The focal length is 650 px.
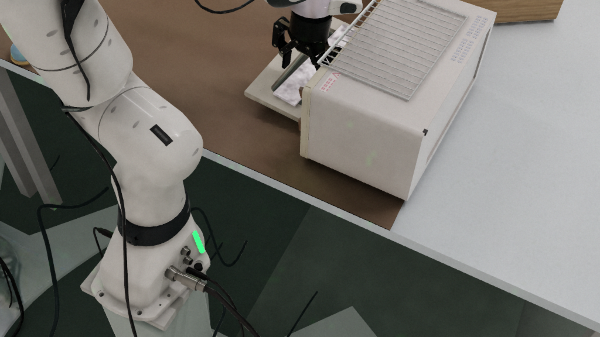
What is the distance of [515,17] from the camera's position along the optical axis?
147.9cm

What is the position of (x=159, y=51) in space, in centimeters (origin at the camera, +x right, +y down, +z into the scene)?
(-30.4, -25.3, 140.4)

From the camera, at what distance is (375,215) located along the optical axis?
1.139m

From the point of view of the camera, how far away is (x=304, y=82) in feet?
4.242

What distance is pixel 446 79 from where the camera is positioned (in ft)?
3.593

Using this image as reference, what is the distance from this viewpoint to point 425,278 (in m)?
1.923

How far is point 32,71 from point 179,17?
34.2 centimetres

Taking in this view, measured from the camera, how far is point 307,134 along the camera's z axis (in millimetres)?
1149

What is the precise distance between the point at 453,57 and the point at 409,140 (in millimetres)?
204

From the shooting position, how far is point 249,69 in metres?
1.373

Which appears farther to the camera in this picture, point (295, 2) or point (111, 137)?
point (295, 2)

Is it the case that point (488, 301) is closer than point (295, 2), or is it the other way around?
point (295, 2)

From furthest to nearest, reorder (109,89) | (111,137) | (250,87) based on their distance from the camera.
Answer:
(250,87) > (111,137) > (109,89)

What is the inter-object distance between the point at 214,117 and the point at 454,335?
0.978 metres

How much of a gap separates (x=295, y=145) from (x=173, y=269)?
32.7cm

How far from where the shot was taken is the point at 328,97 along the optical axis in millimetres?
1063

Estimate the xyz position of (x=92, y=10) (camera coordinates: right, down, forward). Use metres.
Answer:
(-0.238, -0.182, 0.746)

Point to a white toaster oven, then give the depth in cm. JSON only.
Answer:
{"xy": [354, 124], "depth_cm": 107.1}

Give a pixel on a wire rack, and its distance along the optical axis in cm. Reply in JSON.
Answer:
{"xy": [322, 59], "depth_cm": 111.4}
